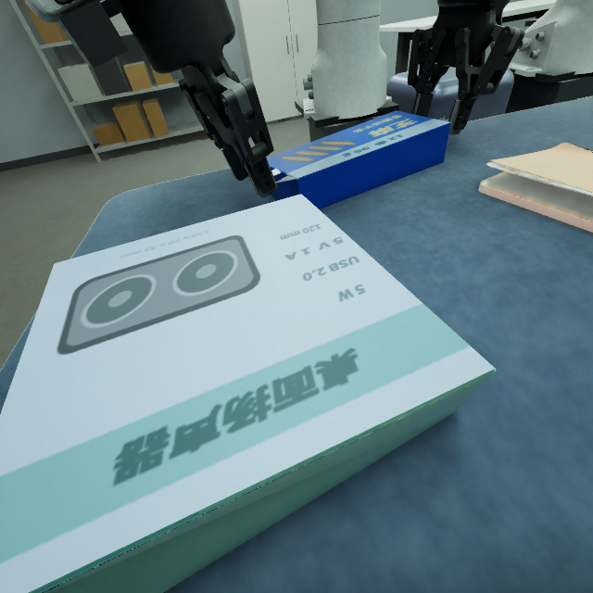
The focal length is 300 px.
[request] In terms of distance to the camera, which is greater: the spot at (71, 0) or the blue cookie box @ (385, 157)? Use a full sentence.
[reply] Depth comparison of the spot at (71, 0) and the blue cookie box @ (385, 157): the farther is the blue cookie box @ (385, 157).
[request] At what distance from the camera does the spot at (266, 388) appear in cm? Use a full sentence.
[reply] Along the camera's viewing axis, the spot at (266, 388) is 10.8cm out.
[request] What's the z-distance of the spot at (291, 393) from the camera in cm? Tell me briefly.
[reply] The spot at (291, 393) lies at roughly 10.6cm from the camera.
